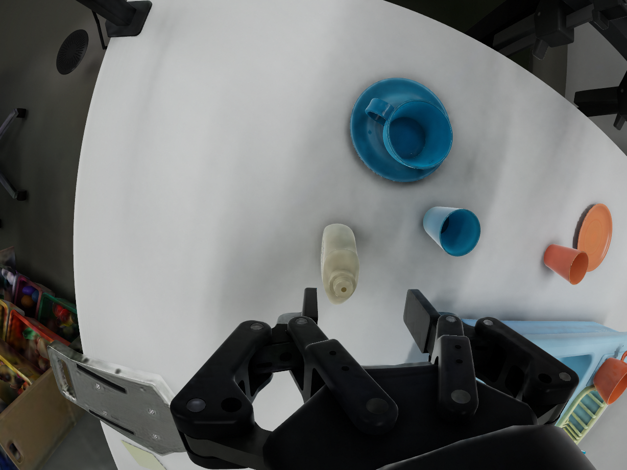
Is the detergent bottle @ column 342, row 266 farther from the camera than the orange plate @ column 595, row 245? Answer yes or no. No.
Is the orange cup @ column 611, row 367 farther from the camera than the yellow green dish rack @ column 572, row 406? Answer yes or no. No.
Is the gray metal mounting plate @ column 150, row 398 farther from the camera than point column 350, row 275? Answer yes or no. Yes.
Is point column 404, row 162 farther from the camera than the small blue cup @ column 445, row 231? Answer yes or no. No.
